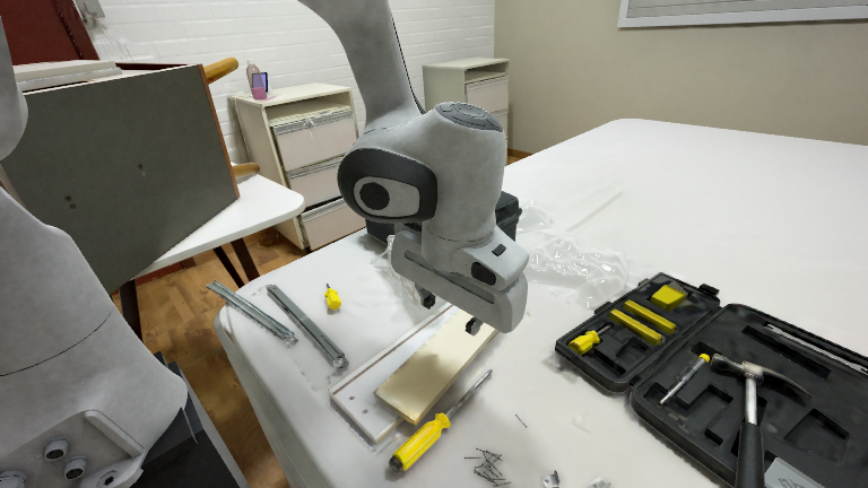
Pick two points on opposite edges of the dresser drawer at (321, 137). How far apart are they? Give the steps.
Actual size ~ 44.1 cm
Edges: (275, 149), (355, 129)
Size in pixels = sqrt((355 - 275)**2 + (149 - 129)**2) = 82 px
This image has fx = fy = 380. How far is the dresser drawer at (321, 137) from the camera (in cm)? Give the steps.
Distance = focal length * actual size / size in pixels = 380 * 44.1 / 82 = 204.4 cm
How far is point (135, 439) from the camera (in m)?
0.372
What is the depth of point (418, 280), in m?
0.527
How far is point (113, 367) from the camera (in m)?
0.362
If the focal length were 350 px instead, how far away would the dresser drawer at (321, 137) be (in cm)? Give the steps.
Distance = focal length * actual size / size in pixels = 350 * 44.1 / 82 = 188.2 cm
